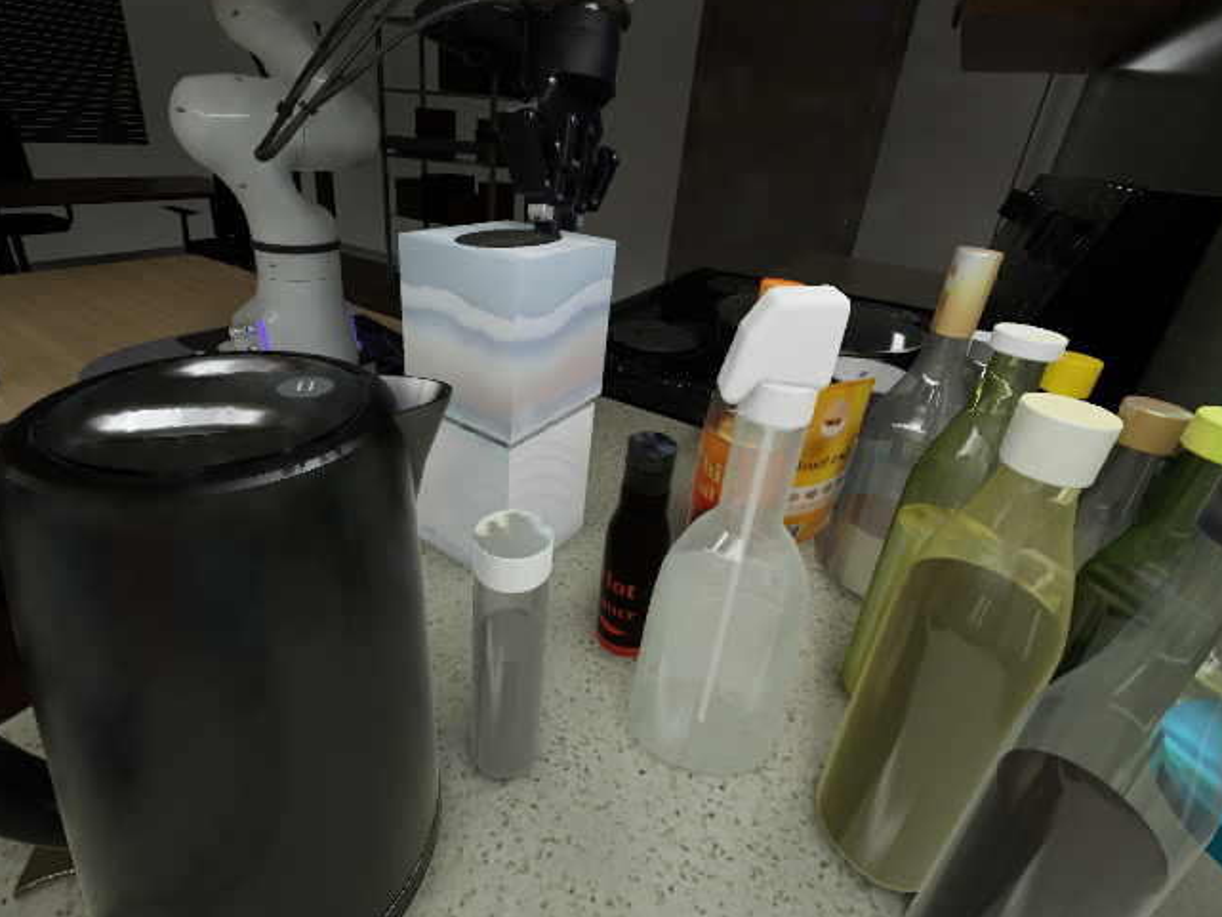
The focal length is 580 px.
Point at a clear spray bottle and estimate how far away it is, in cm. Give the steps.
Location: (717, 611)
Endpoints: (657, 575), (808, 606)
Apparent size = sqrt((808 - 657)^2 + (606 - 575)^2) = 154 px
True size: about 7.8 cm
Distance from the camera = focal length * true size / apparent size = 580 * 7.8 / 154 = 29.4 cm
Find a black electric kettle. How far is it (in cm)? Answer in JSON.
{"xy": [250, 773], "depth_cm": 19.3}
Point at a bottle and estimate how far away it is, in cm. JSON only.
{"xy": [1091, 826], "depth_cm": 19.3}
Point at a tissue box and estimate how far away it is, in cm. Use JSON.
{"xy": [513, 346], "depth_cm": 38.0}
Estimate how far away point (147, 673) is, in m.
0.17
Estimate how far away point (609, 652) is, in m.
0.42
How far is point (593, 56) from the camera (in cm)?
42.1
